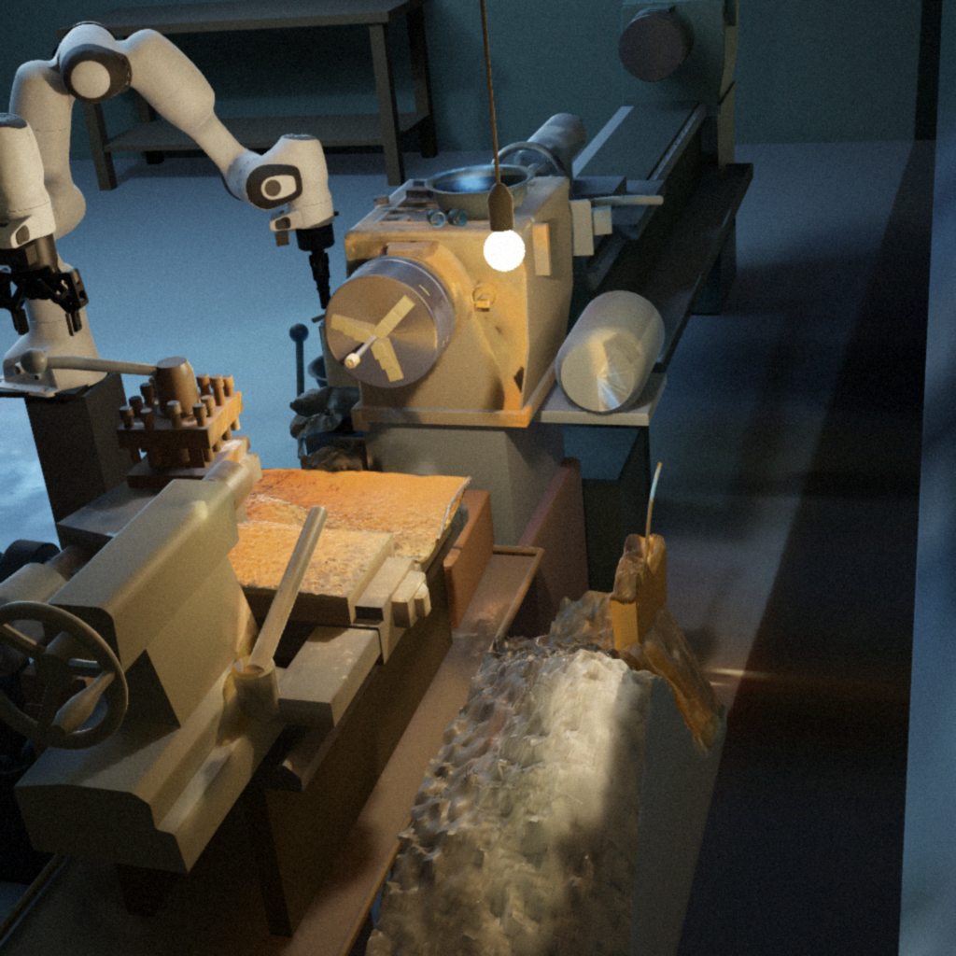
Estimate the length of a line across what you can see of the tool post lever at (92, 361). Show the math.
Physical size ≈ 16.1 cm
Endpoints: (20, 361), (137, 362)
Apparent size = √((137 - 20)² + (362 - 361)²) = 117 px
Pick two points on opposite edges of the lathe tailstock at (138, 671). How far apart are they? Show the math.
Physical size ≈ 40.2 cm
Endpoints: (115, 536), (174, 871)
Apparent size = √((174 - 115)² + (871 - 536)²) = 340 px
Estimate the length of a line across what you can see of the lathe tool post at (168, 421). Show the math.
Physical size ≈ 19.0 cm
Endpoints: (116, 433), (242, 405)
Apparent size = √((242 - 116)² + (433 - 405)²) = 129 px
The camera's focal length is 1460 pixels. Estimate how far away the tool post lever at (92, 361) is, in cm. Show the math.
Depth = focal length × physical size / apparent size = 1460 × 16.1 / 117 = 200.9 cm
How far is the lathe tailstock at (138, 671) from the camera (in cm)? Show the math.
Depth = focal length × physical size / apparent size = 1460 × 40.2 / 340 = 172.6 cm
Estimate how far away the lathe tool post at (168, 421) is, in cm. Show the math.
Depth = focal length × physical size / apparent size = 1460 × 19.0 / 129 = 215.0 cm
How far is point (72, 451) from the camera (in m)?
2.926
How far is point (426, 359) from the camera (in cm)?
250.4
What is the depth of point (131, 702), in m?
1.762
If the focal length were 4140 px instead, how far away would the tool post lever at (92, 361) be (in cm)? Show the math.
Depth = focal length × physical size / apparent size = 4140 × 16.1 / 117 = 569.7 cm
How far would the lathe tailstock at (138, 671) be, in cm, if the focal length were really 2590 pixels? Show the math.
Depth = focal length × physical size / apparent size = 2590 × 40.2 / 340 = 306.2 cm
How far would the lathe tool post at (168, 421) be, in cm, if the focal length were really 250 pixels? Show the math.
Depth = focal length × physical size / apparent size = 250 × 19.0 / 129 = 36.8 cm
